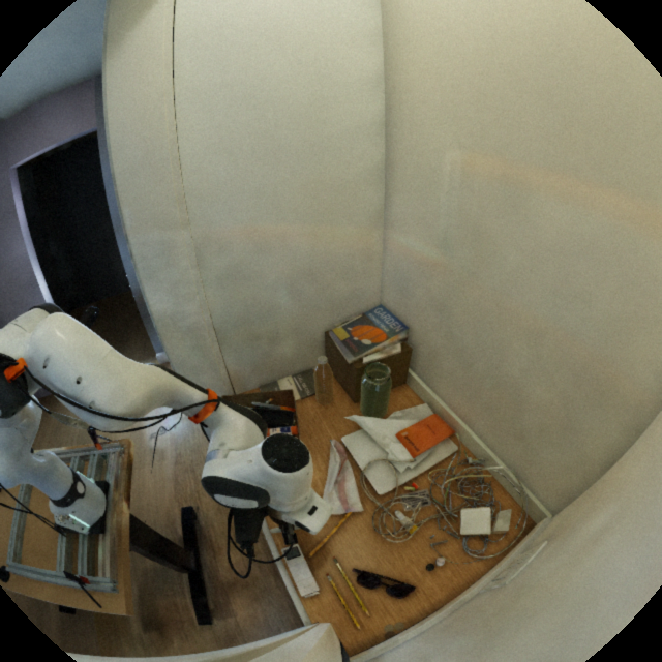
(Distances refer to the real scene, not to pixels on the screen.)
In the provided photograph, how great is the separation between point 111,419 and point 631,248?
2.559ft

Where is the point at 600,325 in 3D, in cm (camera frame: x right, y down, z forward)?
(47.3, -1.0, 34.8)

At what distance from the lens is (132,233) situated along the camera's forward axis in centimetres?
55.6

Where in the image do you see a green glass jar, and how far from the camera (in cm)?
(371,395), 80.8 cm

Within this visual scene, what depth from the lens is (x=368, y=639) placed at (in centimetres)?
34.5

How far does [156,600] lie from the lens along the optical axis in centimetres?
75.2

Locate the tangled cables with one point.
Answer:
[447,489]

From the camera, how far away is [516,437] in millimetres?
582

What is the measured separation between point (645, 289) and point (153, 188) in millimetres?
986

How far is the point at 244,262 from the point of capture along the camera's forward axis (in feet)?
2.482

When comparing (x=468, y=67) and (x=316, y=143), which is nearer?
(x=468, y=67)

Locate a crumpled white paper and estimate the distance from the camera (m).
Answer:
(347,501), 0.644 m

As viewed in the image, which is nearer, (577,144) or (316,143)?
(577,144)

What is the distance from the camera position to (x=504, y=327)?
569 mm

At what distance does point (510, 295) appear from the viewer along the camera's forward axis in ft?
1.747

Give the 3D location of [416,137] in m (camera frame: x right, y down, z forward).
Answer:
(0.227, -0.516, 0.621)

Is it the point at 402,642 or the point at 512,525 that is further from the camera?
the point at 512,525

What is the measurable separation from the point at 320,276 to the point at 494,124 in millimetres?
653

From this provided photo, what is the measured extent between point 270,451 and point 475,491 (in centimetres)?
60.6

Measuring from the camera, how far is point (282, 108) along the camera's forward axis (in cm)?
57.4
